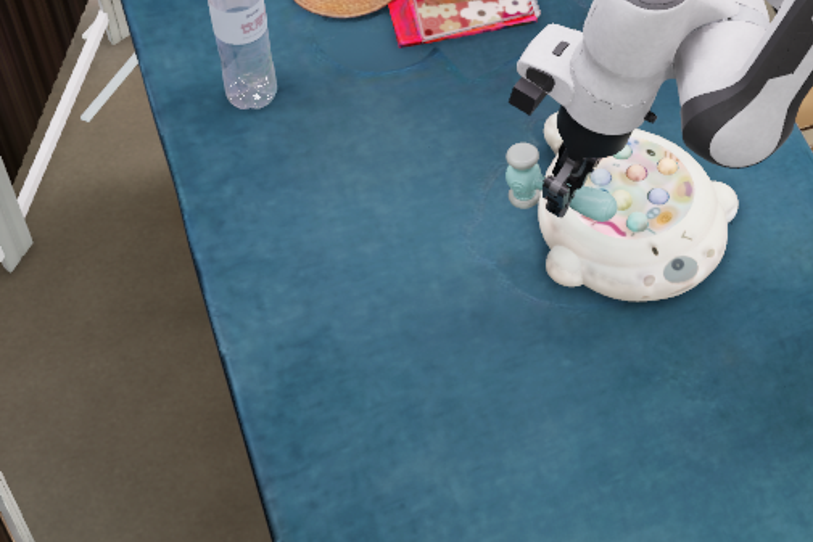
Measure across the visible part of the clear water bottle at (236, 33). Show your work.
Real size ≈ 5.7 cm
Opposite edges: (216, 37), (266, 28)
Apparent size = √((266 - 216)² + (37 - 28)²) = 51 px
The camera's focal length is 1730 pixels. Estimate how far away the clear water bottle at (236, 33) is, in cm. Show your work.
Distance = focal length × real size / apparent size = 1730 × 5.7 / 51 = 193.4 cm
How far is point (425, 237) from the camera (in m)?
1.911
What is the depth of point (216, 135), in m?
1.992
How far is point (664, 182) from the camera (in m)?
1.906
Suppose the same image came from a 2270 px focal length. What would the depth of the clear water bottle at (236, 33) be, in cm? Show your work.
Distance = focal length × real size / apparent size = 2270 × 5.7 / 51 = 253.7 cm
